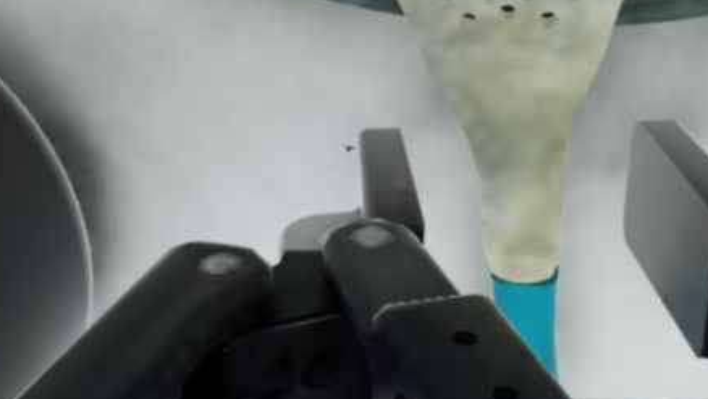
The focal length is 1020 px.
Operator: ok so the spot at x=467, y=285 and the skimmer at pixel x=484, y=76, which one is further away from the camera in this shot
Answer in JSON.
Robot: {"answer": "spot at x=467, y=285"}
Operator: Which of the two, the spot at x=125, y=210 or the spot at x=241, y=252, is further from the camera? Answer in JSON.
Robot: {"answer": "spot at x=125, y=210"}
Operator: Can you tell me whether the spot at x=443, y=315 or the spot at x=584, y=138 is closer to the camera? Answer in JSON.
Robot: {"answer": "spot at x=443, y=315"}
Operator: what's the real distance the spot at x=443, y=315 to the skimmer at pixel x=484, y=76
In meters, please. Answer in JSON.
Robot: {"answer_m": 0.055}
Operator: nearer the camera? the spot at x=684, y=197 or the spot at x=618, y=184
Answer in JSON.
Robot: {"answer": "spot at x=684, y=197"}
